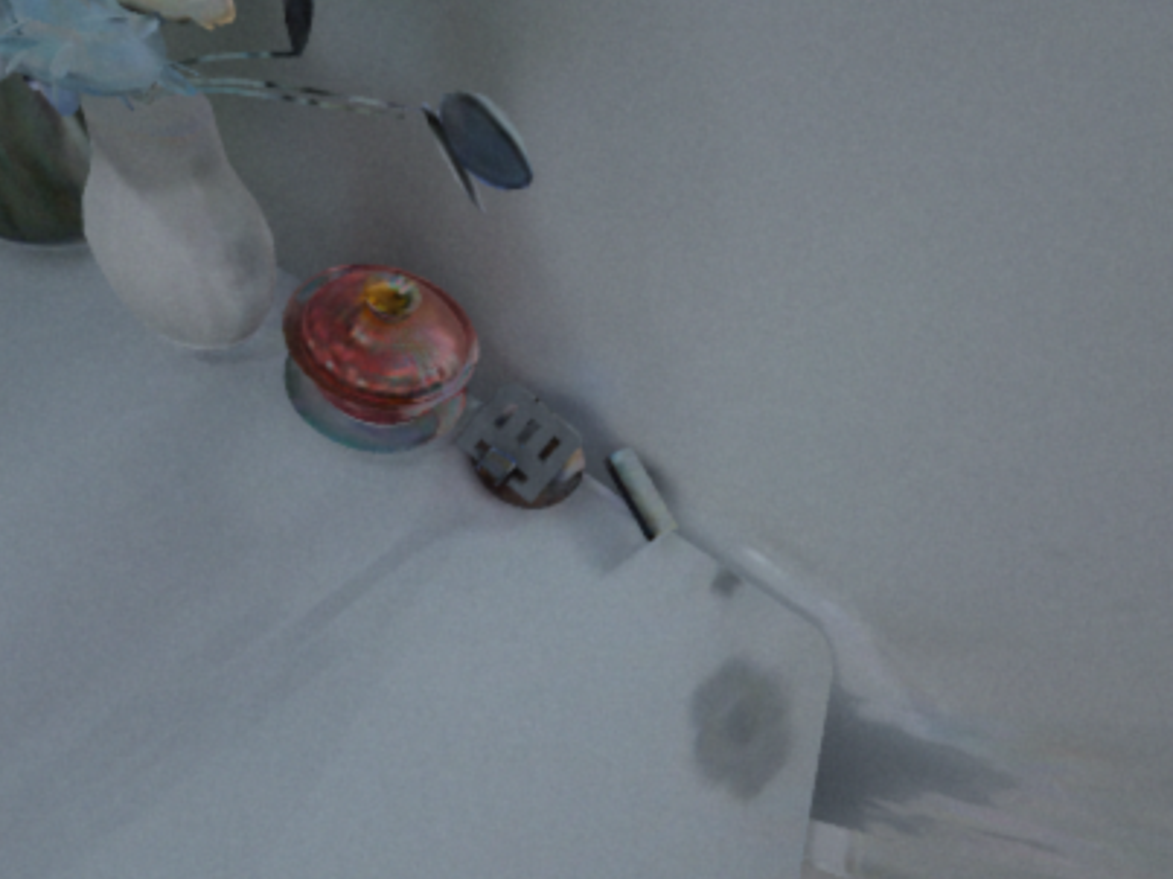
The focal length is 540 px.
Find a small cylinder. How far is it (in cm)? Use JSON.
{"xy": [621, 461], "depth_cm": 47.3}
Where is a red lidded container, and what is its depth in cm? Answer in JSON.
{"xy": [365, 350], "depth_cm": 33.1}
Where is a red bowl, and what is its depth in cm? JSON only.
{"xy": [356, 408], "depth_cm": 35.8}
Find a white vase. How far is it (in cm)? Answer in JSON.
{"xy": [155, 176], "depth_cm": 27.1}
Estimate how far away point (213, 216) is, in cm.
29.9
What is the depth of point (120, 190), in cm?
27.6
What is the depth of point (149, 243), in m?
0.29
